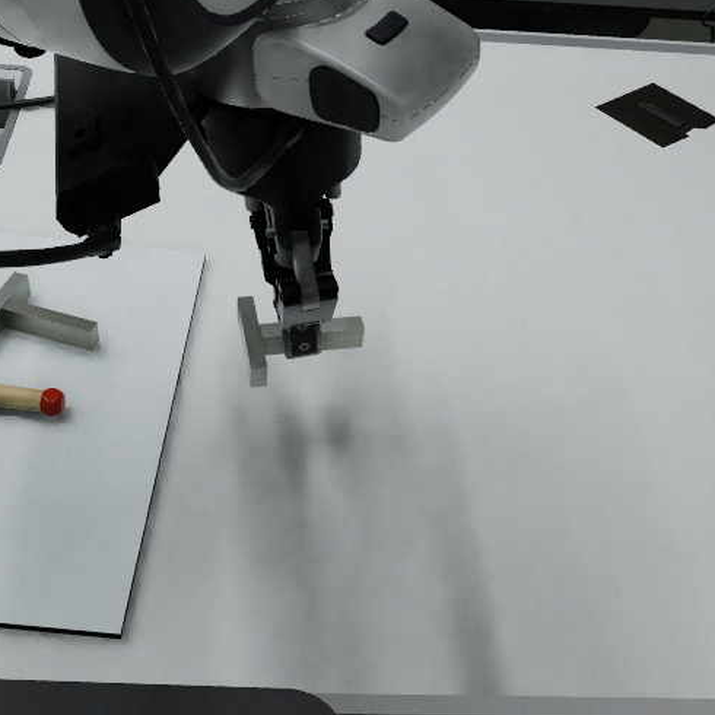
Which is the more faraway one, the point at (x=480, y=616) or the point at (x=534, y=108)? the point at (x=534, y=108)
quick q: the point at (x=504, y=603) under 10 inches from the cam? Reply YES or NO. NO
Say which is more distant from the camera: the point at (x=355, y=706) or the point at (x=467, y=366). the point at (x=467, y=366)
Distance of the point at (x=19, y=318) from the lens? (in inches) 24.3 inches
